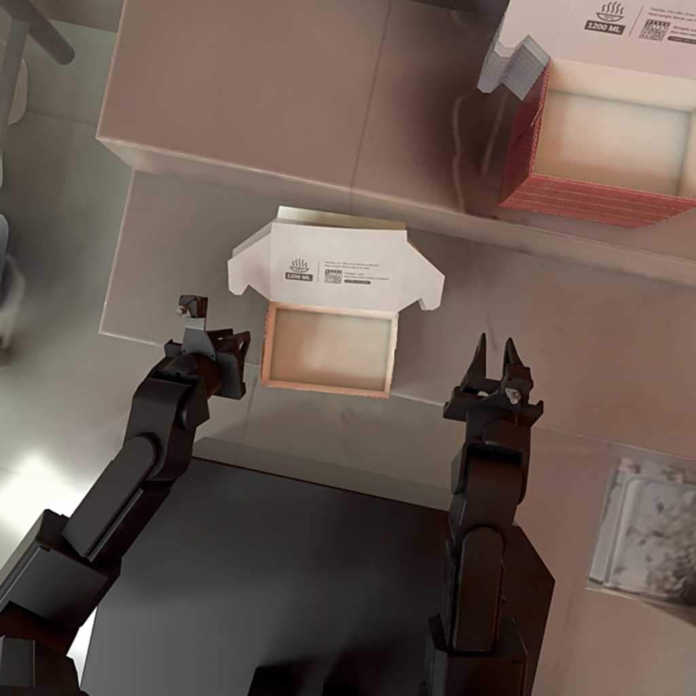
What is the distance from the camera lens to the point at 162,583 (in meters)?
1.077

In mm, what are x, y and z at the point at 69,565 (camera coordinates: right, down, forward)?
(-306, 239, 866)

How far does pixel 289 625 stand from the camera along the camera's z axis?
1075 millimetres

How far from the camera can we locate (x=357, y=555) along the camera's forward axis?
107.4 centimetres

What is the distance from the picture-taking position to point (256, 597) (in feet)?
3.528

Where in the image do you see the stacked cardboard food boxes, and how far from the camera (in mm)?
[544, 186], 829 mm

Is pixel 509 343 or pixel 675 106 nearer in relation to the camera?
pixel 675 106

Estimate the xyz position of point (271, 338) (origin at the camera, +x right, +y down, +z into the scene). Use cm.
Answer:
(-11.0, -1.4, 113.2)

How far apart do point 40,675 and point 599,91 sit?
791 millimetres

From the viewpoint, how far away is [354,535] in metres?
1.075

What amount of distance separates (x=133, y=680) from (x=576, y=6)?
984mm

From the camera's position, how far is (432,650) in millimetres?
890

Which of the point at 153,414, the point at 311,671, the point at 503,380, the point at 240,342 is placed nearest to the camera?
the point at 503,380

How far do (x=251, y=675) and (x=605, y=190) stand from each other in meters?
0.774

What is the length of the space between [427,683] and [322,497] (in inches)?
10.86

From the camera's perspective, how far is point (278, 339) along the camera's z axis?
114.8 cm

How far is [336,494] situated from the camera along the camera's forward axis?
1.075 m

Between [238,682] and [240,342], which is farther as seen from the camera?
[238,682]
